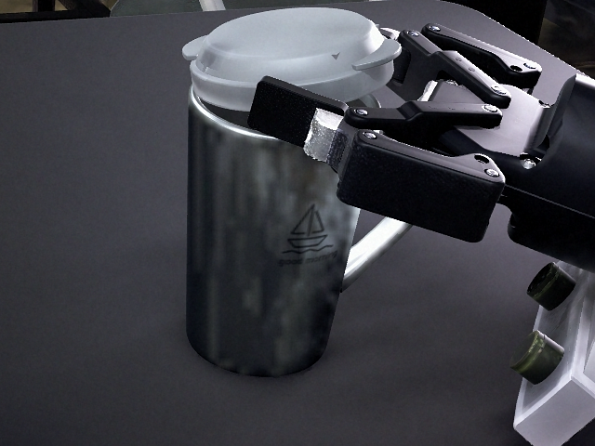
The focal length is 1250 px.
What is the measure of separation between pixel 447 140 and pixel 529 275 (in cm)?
21.3

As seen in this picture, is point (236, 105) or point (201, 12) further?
point (201, 12)

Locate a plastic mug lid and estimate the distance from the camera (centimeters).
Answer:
(257, 43), 51.7 centimeters

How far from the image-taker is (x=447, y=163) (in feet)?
1.52

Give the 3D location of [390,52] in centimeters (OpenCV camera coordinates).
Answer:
(3.8, -7.0, 51.4)

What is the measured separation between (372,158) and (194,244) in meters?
0.12

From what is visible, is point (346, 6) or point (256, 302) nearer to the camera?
point (256, 302)

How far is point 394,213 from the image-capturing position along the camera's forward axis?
0.47 metres

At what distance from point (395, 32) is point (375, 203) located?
0.444 feet

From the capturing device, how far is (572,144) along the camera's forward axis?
0.49 meters

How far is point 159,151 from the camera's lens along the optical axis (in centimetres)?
77.0

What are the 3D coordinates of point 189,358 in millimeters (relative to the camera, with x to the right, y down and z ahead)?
(-50, 63, 583)

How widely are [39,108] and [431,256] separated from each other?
28.0 cm

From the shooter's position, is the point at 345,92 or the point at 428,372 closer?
the point at 345,92

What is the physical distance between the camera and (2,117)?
0.79 metres

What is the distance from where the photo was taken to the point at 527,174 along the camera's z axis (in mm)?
491

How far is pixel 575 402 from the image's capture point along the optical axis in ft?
1.66

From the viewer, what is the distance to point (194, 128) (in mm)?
532
